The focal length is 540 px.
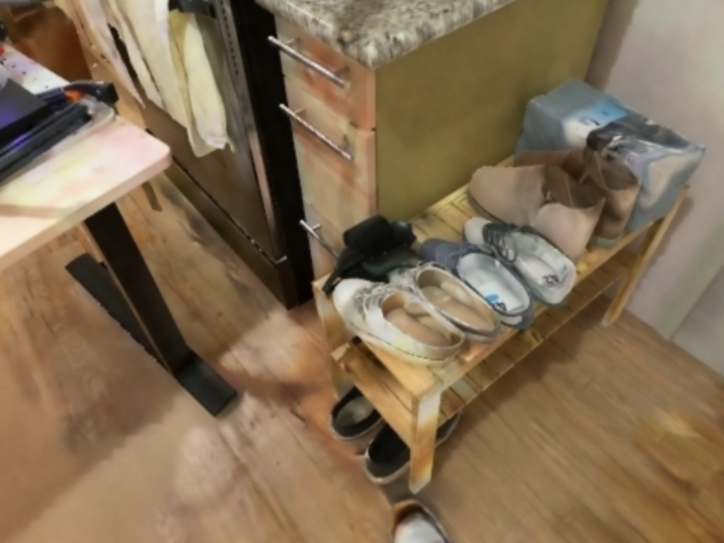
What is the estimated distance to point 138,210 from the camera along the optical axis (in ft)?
5.696

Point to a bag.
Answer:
(604,115)

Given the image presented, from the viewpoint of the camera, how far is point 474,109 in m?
0.972

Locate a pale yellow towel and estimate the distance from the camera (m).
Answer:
[183,95], 0.963 m

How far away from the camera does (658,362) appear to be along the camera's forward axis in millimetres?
1333

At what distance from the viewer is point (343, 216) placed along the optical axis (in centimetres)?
104.4

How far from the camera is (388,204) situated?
38.44 inches

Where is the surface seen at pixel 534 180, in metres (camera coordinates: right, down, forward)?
(0.283, -0.151, 0.908)

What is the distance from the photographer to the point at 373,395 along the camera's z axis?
105.1 cm

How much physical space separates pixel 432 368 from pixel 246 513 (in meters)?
0.583

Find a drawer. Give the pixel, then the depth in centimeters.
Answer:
[329,174], 99.6 centimeters

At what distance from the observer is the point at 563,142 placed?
990 mm

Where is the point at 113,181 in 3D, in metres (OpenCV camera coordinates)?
(-0.331, -0.120, 0.694)

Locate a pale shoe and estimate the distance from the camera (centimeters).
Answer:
(394,334), 82.1 centimeters

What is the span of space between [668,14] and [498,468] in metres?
0.929

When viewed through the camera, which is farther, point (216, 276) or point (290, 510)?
point (216, 276)

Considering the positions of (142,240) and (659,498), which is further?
(142,240)

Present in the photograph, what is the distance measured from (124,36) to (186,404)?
2.730 ft

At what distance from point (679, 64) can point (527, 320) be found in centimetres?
57.4

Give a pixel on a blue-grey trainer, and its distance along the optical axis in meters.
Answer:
[484, 267], 0.926 meters

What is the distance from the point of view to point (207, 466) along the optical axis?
1.192 meters
